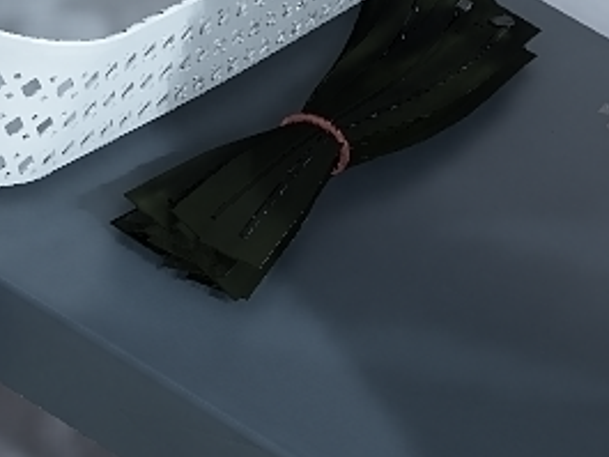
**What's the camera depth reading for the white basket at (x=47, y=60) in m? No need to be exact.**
around 1.4 meters

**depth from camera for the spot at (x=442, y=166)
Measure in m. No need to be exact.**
around 1.5 meters

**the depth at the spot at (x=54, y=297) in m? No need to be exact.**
around 1.4 meters

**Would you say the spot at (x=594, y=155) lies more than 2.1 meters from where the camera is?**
no

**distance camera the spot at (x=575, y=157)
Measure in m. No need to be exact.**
around 1.6 meters

